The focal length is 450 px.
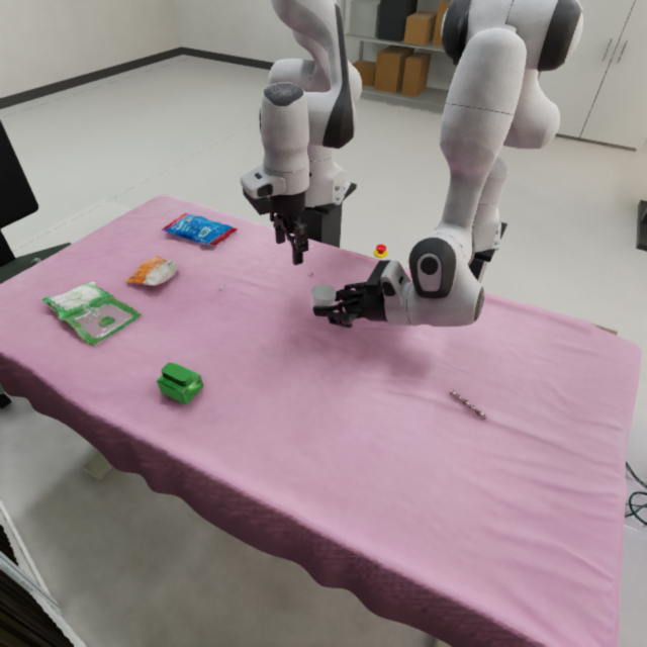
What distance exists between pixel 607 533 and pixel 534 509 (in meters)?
0.107

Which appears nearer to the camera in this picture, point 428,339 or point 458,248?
point 458,248

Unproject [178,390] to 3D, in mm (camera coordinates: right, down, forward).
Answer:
(-267, 124, 834)

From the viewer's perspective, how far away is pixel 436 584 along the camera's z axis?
2.078ft

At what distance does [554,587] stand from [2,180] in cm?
182.3

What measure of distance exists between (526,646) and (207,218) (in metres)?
1.228

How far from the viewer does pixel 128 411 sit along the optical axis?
2.763 ft

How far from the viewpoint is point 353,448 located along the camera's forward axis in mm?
797

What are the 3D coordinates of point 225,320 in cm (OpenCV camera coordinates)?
(-22.2, -0.6, 103.0)

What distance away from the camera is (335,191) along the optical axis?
1.433 m

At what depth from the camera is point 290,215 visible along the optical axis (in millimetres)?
906

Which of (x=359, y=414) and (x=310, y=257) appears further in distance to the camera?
(x=310, y=257)

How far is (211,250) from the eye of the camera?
4.058ft

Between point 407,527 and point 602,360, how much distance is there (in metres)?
0.587

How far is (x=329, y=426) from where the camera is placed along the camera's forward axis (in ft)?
2.722

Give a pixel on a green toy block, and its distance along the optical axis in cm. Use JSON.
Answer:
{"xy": [181, 376], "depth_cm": 83.8}

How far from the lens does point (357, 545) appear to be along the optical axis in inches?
26.39

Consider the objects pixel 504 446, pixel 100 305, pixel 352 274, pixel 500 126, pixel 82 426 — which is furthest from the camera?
pixel 352 274
